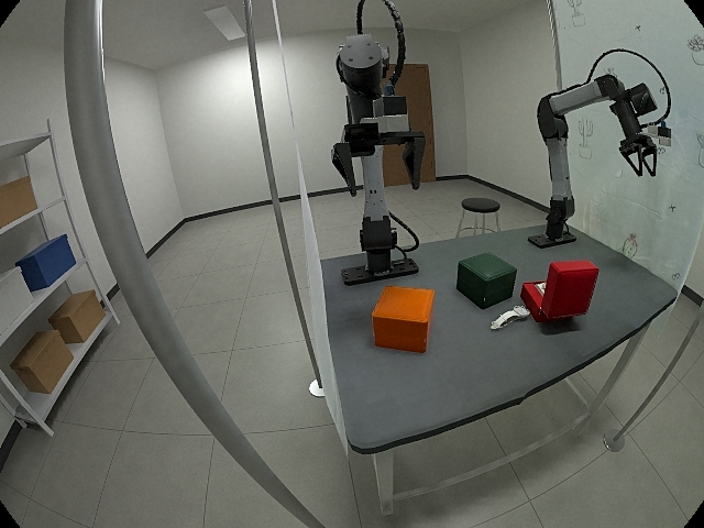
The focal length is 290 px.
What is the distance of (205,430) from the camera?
1103 millimetres

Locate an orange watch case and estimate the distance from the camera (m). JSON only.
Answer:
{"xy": [411, 333], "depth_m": 0.485}

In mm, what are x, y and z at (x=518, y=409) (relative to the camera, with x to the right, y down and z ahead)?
(739, 646, 1038)

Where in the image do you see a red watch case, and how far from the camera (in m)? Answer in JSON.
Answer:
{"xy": [559, 292], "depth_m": 0.433}

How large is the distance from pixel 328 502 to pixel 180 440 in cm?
75.8

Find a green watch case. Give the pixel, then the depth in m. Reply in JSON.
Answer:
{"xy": [482, 278], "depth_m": 0.558}

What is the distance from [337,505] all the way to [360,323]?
0.773 metres

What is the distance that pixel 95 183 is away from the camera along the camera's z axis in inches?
3.74

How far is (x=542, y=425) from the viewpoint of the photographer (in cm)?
93.2

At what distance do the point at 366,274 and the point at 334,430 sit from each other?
77.9cm

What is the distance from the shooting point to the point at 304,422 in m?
1.151

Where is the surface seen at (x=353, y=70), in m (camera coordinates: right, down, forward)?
(0.002, -0.257, 0.330)

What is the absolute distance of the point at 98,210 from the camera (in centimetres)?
10.0

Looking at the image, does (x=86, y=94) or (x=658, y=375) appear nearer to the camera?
(x=86, y=94)

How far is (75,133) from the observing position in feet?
0.269

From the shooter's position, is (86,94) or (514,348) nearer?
(86,94)

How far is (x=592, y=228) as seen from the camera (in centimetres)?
81.1

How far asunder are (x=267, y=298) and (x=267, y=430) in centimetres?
112.9

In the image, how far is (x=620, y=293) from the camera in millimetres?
530

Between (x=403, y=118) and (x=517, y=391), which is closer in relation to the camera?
(x=403, y=118)

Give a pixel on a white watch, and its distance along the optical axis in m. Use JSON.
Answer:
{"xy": [504, 319], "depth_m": 0.517}
